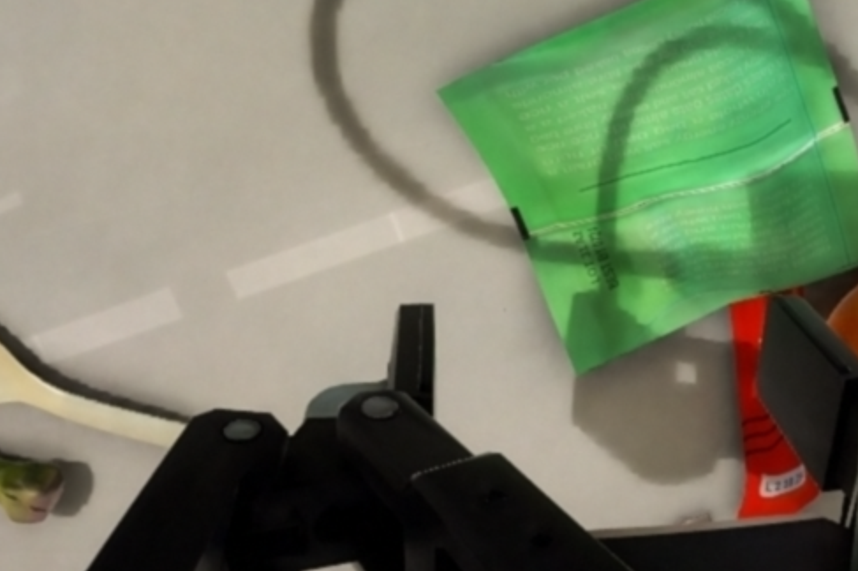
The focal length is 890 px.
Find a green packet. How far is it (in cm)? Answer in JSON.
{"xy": [703, 141], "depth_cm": 22.3}
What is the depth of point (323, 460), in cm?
11.4
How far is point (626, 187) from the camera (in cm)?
23.1
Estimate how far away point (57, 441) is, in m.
0.266
